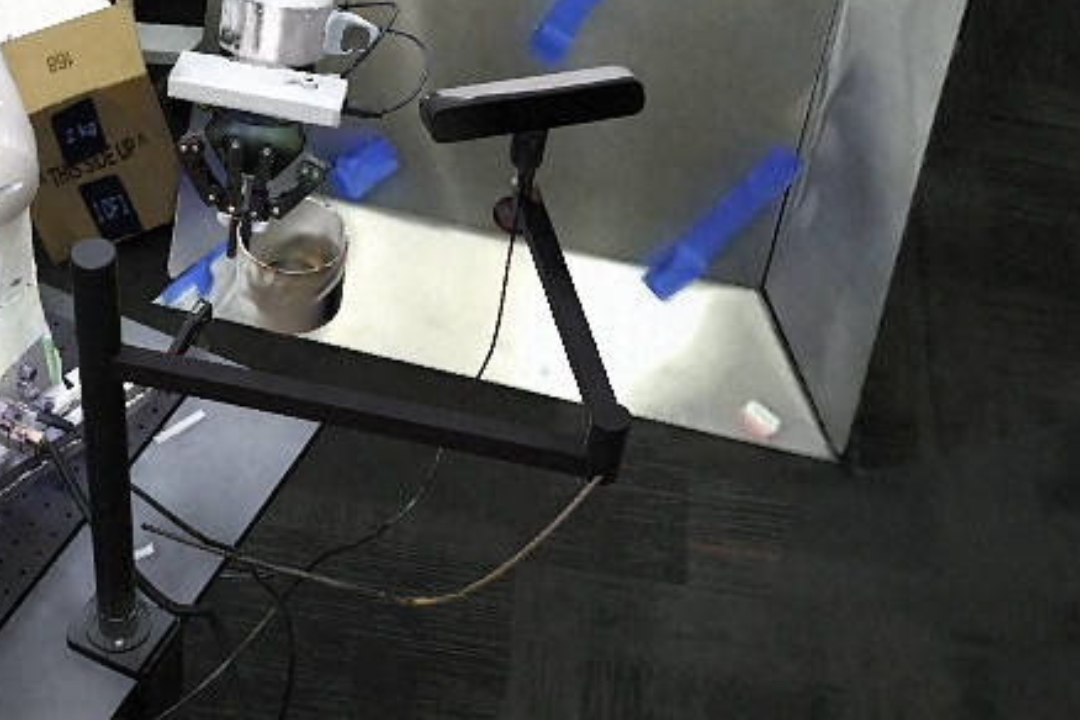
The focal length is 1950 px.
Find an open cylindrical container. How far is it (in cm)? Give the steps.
Location: (284, 255)
Endpoints: (237, 266), (345, 266)
Size in pixels = 345 - 237 = 108 px
Physical size ≈ 8.9 cm
Depth = focal length · physical size / size in pixels = 1950 · 8.9 / 108 = 160.7 cm
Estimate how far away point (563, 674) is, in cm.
262.9
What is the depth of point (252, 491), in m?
1.883
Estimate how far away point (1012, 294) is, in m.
3.230
